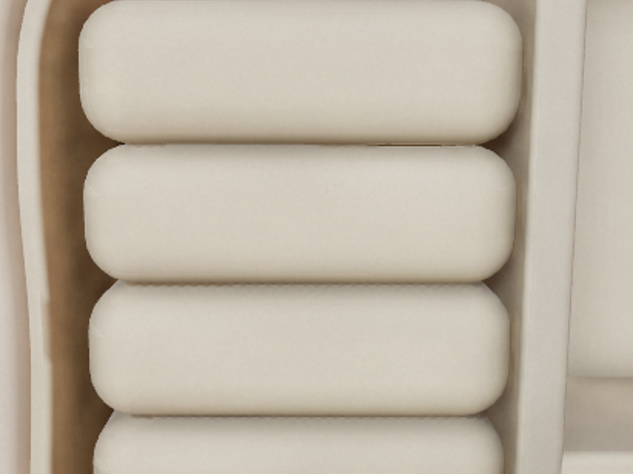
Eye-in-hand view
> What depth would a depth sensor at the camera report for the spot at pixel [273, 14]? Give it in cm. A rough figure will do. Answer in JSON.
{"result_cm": 7}
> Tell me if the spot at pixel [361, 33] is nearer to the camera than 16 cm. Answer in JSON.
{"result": true}
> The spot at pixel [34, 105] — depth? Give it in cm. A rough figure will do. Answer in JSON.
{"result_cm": 7}
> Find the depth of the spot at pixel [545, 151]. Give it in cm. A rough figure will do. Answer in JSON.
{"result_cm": 7}
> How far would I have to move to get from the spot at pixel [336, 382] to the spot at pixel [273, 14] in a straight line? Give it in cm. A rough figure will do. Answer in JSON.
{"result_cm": 3}
